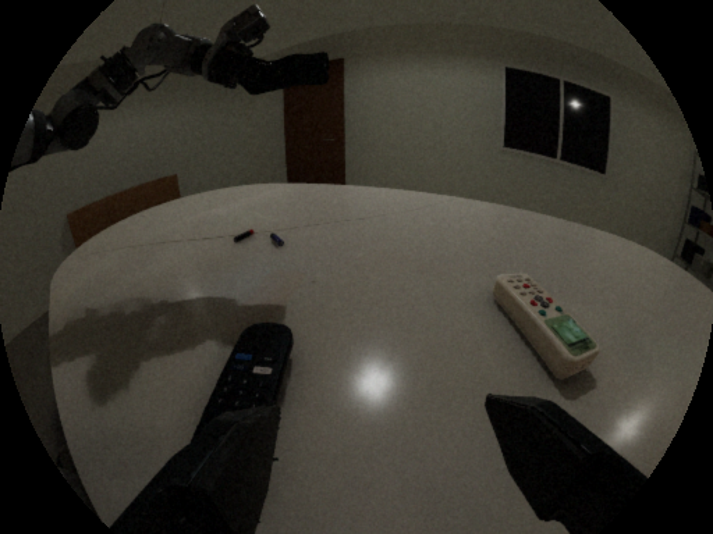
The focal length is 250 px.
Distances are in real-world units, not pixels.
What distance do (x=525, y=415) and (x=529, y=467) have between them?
0.055 feet

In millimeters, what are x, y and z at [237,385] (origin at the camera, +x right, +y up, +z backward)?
(-73, -73, -127)

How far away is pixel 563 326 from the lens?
0.155 metres

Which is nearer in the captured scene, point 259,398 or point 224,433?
point 224,433

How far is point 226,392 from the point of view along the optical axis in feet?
0.397

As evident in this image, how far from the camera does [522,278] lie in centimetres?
22.5

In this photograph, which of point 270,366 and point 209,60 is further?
point 209,60

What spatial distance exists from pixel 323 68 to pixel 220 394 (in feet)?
1.075

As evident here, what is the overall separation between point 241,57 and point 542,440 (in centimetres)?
37.2

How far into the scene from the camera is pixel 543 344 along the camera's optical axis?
6.11 inches

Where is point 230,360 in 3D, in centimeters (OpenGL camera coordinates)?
(-8.6, -6.4, -14.6)

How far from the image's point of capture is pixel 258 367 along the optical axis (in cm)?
14.1

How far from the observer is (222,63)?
19.6cm

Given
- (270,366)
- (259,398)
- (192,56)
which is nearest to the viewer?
(259,398)

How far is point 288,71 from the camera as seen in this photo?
0.220m

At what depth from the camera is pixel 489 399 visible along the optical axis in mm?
73

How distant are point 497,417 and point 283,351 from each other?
135 mm
